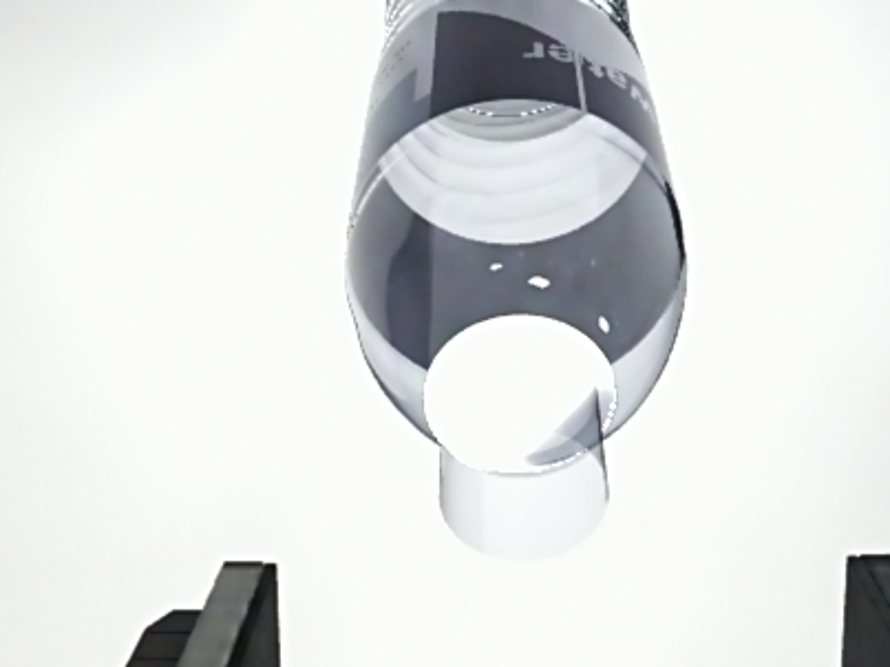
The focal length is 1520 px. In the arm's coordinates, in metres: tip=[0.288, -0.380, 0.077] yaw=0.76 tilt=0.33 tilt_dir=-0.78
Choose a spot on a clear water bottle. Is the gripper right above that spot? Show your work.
Clear water bottle: pixel (469, 230)
Where the gripper would land: (544, 328)
Error right in the image ≈ -0.012 m
Error up in the image ≈ 0.010 m
Image right, in the arm's axes = (cos(yaw), sin(yaw)) = (cos(0.76), sin(0.76)) = (0.725, 0.689)
Image up, in the arm's axes = (-sin(yaw), cos(yaw)) = (-0.689, 0.725)
Move = error right × image right + error up × image up = -0.012 × (0.725, 0.689) + 0.010 × (-0.689, 0.725) = (-0.016, -0.001) m
New position = tip + move = (0.288, -0.380) + (-0.016, -0.001) = (0.272, -0.381) m
Length of the move = √((-0.016)² + (-0.001)²) = 0.016 m
Lined up (within 0.02 m)? 0.016 < 0.02, so yes
